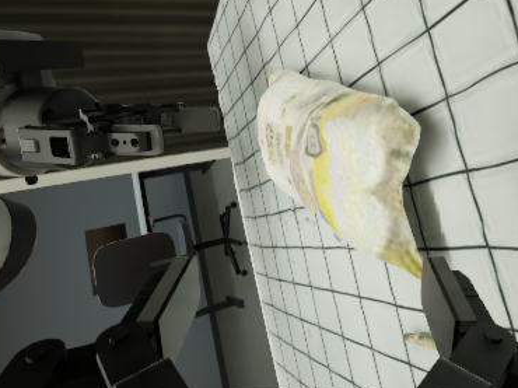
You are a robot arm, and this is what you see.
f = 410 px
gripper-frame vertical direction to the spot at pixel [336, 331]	down
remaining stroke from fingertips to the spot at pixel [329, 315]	17.7 cm
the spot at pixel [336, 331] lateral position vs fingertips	1.8 cm to the right
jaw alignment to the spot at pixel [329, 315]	1.2 cm to the right, 16.7 cm down
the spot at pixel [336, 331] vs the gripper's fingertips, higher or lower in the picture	lower
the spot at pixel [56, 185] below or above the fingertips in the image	above
